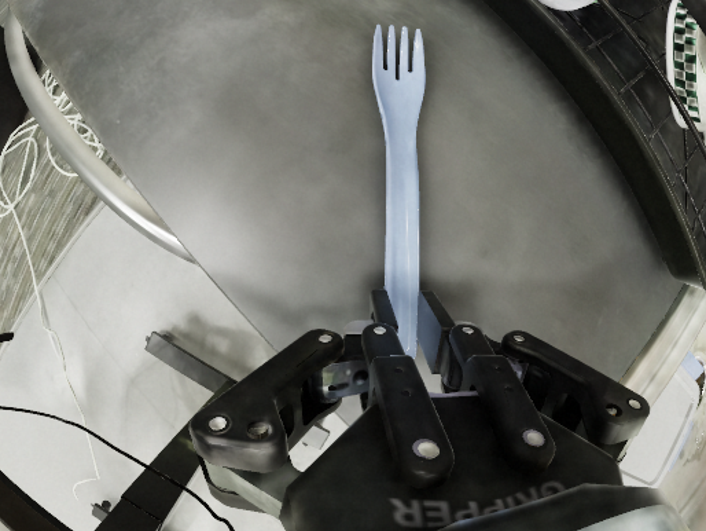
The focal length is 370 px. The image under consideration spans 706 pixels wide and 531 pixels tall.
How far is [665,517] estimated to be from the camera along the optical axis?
27 mm

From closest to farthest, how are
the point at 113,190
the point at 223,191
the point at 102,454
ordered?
the point at 223,191, the point at 113,190, the point at 102,454

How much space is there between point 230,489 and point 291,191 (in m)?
0.131

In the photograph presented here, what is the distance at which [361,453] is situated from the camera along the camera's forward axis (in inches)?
2.81

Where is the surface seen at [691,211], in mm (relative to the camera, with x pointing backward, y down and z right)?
(-176, -47, 233)

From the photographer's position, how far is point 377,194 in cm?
17.3

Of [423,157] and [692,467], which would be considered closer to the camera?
[423,157]

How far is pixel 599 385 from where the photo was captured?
9.0cm

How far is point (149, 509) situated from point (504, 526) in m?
0.497

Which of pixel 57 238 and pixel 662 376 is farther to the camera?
pixel 57 238

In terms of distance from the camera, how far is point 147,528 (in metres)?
0.308

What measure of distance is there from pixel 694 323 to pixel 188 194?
0.346m

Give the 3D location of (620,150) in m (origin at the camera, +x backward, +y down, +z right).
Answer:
(-0.160, -0.068, 0.147)

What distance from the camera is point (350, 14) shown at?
0.177 meters

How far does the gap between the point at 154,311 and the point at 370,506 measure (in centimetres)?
111.2

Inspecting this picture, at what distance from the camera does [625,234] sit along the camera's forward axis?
185 mm

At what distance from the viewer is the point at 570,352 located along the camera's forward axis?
17.9 cm
